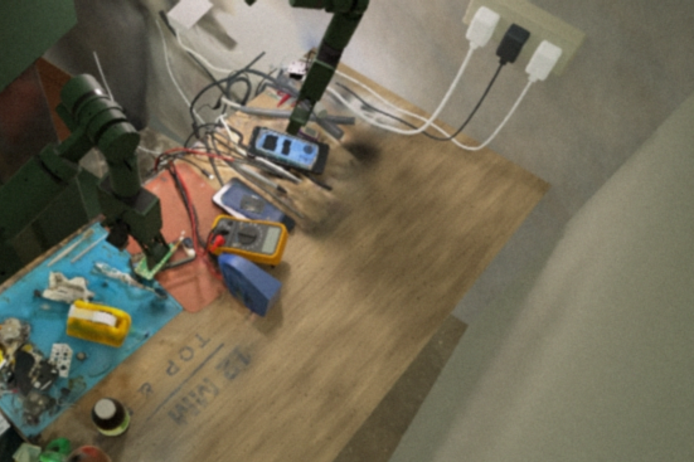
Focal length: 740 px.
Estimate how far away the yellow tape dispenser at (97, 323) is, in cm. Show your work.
True size ≈ 10.7 cm
Opposite edges: (68, 316), (128, 331)
Apparent size = sqrt((128 - 68)^2 + (331 - 316)^2) = 62 px
Depth = focal length * true size / apparent size = 740 * 10.7 / 62 = 127.7 cm
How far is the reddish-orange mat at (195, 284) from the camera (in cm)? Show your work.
True size ≈ 9.5 cm
Opposite edges: (181, 264), (210, 303)
Apparent size = sqrt((210 - 181)^2 + (303 - 264)^2) = 49 px
Depth = focal length * true size / apparent size = 740 * 9.5 / 49 = 143.5 cm
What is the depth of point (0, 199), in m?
1.01
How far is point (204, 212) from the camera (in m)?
1.47
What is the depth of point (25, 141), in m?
1.36
